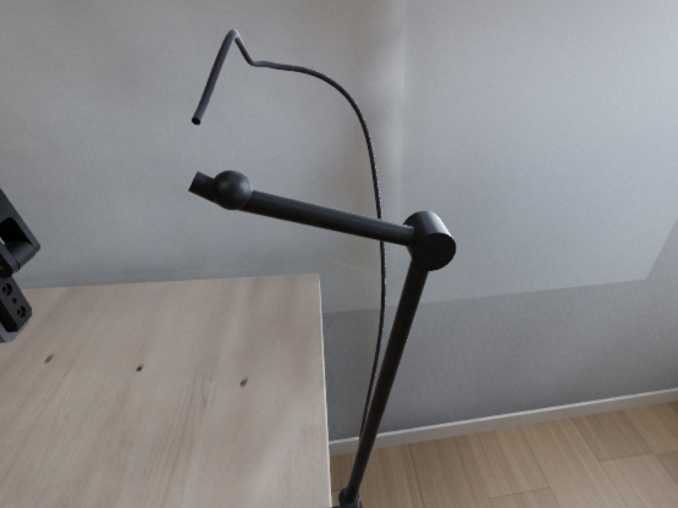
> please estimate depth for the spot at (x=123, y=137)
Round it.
about 25 inches
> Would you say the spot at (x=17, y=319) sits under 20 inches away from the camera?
yes
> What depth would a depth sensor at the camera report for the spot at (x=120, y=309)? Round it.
about 28 inches
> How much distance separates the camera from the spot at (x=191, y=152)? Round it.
about 26 inches
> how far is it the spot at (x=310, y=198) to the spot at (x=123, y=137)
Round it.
about 12 inches
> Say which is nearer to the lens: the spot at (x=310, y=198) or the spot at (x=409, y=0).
the spot at (x=409, y=0)
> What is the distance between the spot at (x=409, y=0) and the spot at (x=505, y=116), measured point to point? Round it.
about 10 inches
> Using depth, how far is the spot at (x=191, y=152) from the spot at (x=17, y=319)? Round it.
about 19 inches
